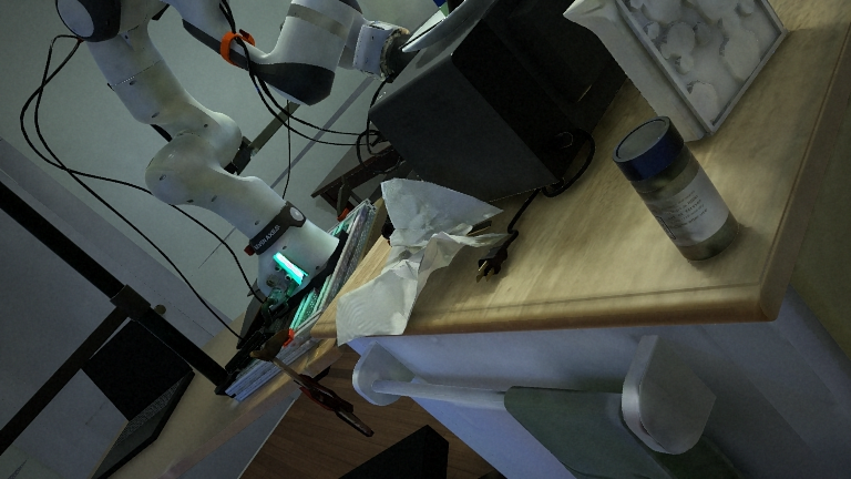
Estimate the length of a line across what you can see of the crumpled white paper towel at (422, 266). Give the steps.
True size ≈ 19.5 cm
Endpoints: (397, 334), (451, 189)
Apparent size = sqrt((451 - 397)^2 + (334 - 189)^2) = 155 px
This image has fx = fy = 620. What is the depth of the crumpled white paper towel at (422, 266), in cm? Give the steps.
Distance from the camera = focal length * true size / apparent size = 620 * 19.5 / 155 = 78.0 cm
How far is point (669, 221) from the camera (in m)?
0.443
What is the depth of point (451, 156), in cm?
77.6
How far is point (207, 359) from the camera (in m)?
1.231
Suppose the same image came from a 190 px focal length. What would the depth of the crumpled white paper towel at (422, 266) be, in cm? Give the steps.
Distance from the camera = focal length * true size / apparent size = 190 * 19.5 / 155 = 23.9 cm
